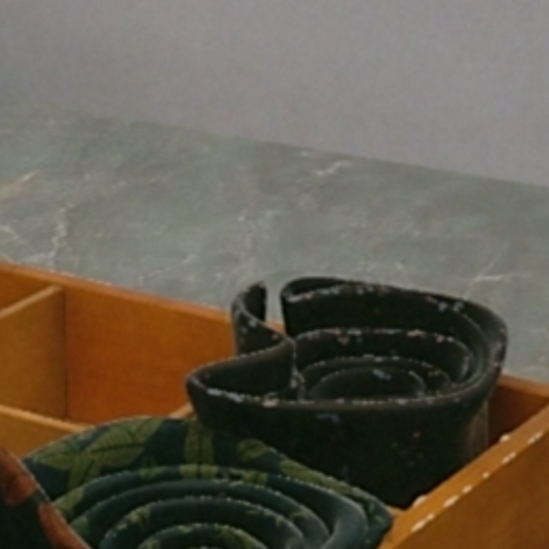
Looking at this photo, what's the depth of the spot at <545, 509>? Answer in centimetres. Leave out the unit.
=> 67.0
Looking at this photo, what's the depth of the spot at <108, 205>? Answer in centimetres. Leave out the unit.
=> 99.5
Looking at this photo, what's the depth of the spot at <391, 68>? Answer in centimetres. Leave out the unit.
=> 112.4
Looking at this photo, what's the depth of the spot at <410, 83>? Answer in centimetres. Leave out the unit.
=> 112.2
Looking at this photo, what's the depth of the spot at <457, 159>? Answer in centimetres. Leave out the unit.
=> 112.3
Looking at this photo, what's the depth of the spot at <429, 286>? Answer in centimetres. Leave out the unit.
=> 90.7
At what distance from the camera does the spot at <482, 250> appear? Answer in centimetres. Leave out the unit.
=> 94.2
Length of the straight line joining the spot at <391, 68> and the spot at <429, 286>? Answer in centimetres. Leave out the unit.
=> 23.8
